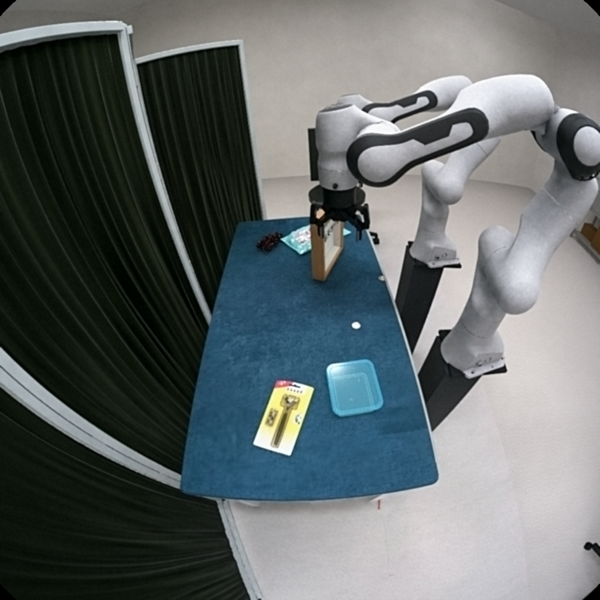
The surface at 208,397 and the yellow razor package seen at 289,419 are 23.6 cm apart.
Taking depth into account, the surface at 220,94 and the surface at 210,261 are 92.3 cm apart.
The yellow razor package seen at 289,419 sits 67.5 cm from the camera.
Of the surface at 105,314 and the surface at 139,335, the lower depth value goes to the surface at 105,314.
